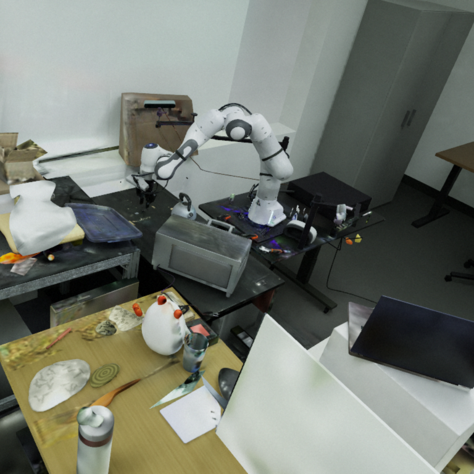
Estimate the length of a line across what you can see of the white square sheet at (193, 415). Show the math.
Physical span ≈ 14.1 cm
Edges: (183, 397), (203, 433)
Span in the image = sqrt((203 - 183)^2 + (433 - 397)^2) = 41 px
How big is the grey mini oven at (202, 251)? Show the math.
Physical span ≈ 42.9 cm
Edges: (155, 233), (245, 267)
Span in the image = sqrt((245 - 155)^2 + (267 - 233)^2) = 96 px
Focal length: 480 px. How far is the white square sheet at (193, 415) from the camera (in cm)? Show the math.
Distance from the camera = focal length * physical span / span in the image = 480 * 14.1 / 41 = 165.1 cm
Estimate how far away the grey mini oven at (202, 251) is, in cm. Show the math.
Distance from the camera = focal length * physical span / span in the image = 480 * 42.9 / 96 = 214.5 cm
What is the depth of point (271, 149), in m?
2.313
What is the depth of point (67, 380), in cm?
157.8
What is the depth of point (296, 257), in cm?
379.7
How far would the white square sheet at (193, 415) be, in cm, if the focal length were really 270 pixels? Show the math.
Distance from the camera = focal length * physical span / span in the image = 270 * 14.1 / 41 = 92.9 cm
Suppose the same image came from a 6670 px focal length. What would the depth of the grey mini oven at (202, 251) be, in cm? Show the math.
Distance from the camera = focal length * physical span / span in the image = 6670 * 42.9 / 96 = 2980.7 cm
